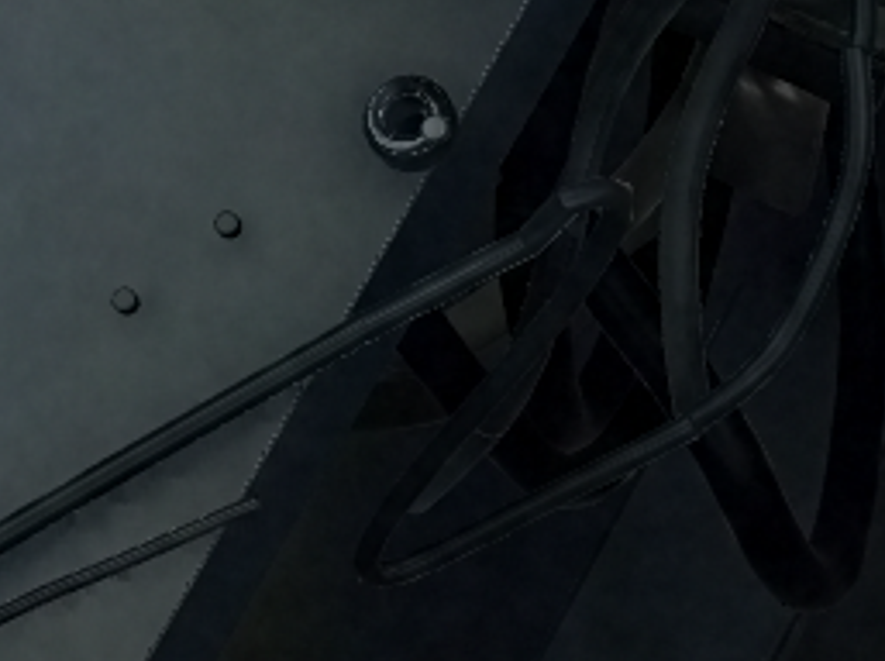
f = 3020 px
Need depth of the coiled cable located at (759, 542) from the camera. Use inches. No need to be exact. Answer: 15
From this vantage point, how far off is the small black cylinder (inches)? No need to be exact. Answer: 13
